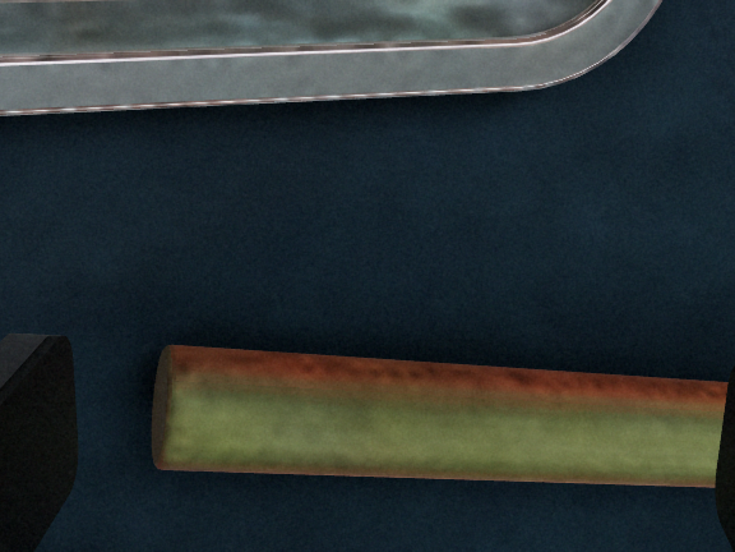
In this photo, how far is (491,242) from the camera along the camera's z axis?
0.866ft

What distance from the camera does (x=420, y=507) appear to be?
277 mm

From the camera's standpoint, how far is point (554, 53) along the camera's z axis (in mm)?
235

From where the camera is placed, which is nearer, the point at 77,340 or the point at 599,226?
the point at 77,340

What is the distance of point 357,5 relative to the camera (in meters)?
0.23

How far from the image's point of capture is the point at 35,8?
0.22m

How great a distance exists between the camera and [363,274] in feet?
0.85

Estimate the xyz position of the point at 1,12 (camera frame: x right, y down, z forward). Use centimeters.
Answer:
(-7.0, -5.0, 21.8)

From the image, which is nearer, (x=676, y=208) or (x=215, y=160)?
(x=215, y=160)

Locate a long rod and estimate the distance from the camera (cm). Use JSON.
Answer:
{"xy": [560, 427], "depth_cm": 25.1}

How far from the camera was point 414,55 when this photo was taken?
0.745 ft

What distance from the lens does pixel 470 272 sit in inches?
10.42

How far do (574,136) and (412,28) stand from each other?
0.05 metres

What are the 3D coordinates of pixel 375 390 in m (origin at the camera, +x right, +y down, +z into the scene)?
(0.002, 0.024, 0.241)

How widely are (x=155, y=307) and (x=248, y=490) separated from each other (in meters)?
0.05

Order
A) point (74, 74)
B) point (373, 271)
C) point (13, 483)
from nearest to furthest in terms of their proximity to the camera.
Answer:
1. point (13, 483)
2. point (74, 74)
3. point (373, 271)

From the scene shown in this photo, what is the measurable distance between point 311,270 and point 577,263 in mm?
65

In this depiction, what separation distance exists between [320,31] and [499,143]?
54mm
